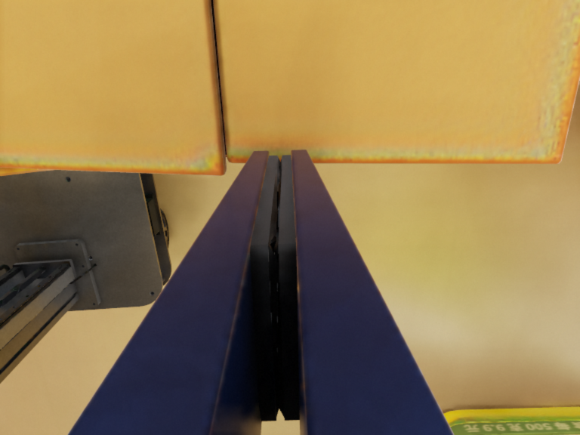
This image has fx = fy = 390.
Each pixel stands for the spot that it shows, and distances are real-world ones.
the spot at pixel (495, 0) ↔ the spot at pixel (115, 287) distance - 108.6 cm
farther from camera (the spot at pixel (115, 287) vs the spot at pixel (495, 423)) - The spot at pixel (495, 423)
the spot at pixel (473, 149) or the spot at pixel (177, 252) in front - The spot at pixel (473, 149)
the spot at pixel (60, 336) observed depth - 150.5 cm
